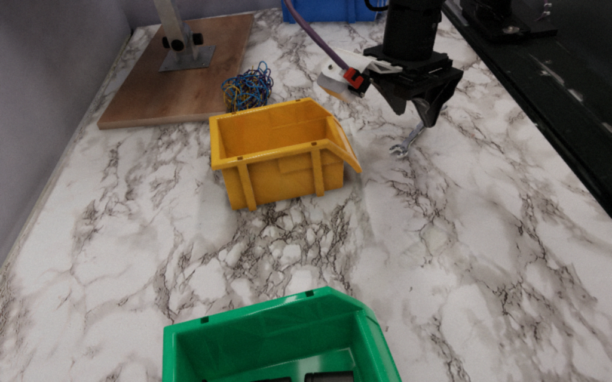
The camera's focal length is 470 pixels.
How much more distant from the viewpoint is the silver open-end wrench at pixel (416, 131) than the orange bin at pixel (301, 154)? 119 mm
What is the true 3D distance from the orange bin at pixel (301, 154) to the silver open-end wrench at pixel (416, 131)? 208 mm
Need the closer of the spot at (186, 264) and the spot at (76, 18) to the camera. the spot at (186, 264)
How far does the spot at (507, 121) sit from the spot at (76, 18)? 793 mm
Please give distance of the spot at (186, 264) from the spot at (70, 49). 544 mm
